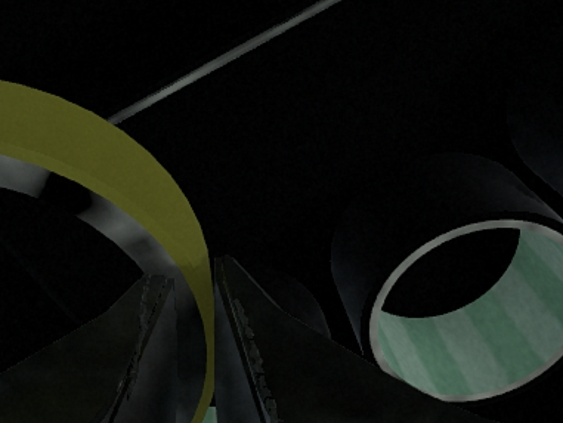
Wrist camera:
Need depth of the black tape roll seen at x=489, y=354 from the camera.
0.292m
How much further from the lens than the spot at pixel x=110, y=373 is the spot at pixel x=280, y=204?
0.222m
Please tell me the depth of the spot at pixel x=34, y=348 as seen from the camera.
0.261m
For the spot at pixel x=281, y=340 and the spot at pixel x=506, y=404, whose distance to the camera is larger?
the spot at pixel x=506, y=404
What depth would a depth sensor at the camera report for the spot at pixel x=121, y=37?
0.238m
